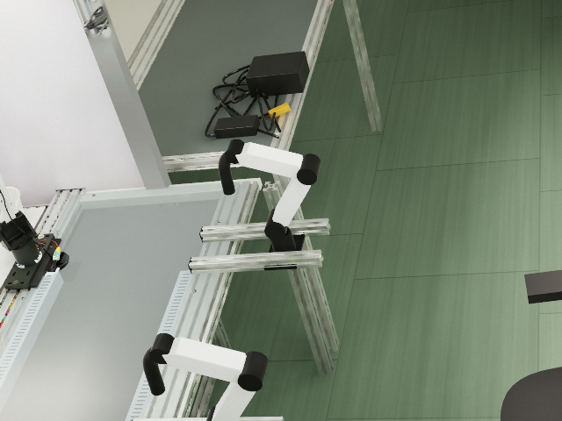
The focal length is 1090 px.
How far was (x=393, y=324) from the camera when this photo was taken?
3400 millimetres

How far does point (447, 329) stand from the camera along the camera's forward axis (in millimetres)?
3331

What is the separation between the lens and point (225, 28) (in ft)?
11.754

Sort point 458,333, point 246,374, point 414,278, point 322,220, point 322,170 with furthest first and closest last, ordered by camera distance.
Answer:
point 322,170, point 414,278, point 458,333, point 322,220, point 246,374

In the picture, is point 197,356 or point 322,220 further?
point 322,220

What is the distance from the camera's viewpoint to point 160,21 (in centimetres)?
373.5

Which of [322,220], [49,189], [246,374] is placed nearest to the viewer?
[246,374]

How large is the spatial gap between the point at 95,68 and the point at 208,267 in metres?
0.600

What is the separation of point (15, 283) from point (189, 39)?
47.60 inches

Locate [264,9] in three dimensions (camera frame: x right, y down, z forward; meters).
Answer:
(-0.054, -0.672, 3.626)

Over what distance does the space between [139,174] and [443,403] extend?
3.545ft

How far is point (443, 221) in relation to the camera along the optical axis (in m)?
3.740

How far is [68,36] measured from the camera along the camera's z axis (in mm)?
2701

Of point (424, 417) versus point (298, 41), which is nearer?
point (424, 417)

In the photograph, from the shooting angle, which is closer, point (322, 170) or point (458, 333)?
point (458, 333)

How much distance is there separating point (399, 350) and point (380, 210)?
0.702m

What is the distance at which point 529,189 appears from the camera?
12.356ft

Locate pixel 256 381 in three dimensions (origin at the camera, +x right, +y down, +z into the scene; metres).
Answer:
(-0.043, 0.303, 1.932)

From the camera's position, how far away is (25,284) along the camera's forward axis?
8.839 feet

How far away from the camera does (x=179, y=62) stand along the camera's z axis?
3469mm

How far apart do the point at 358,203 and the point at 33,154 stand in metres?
1.364

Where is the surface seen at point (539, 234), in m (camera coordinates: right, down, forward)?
(0.849, 0.079, 3.572)

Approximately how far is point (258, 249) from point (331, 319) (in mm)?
616
